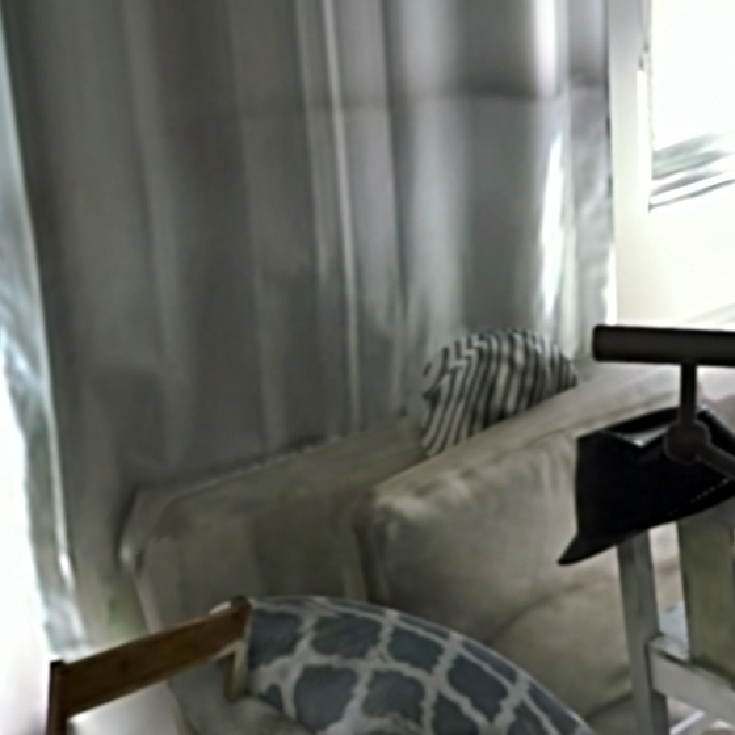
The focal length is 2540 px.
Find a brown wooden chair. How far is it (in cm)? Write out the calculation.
Position in the image: (106, 668)
Endpoints: (45, 715), (249, 644)
Size in the image = sqrt((249 - 45)**2 + (715 - 644)**2) = 216 px
Real size ~ 24.4 cm
Distance from the camera = focal length * real size / size in the image = 2540 * 24.4 / 216 = 286.9 cm
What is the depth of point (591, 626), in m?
3.309
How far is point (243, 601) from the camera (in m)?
2.905
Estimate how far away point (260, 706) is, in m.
2.926
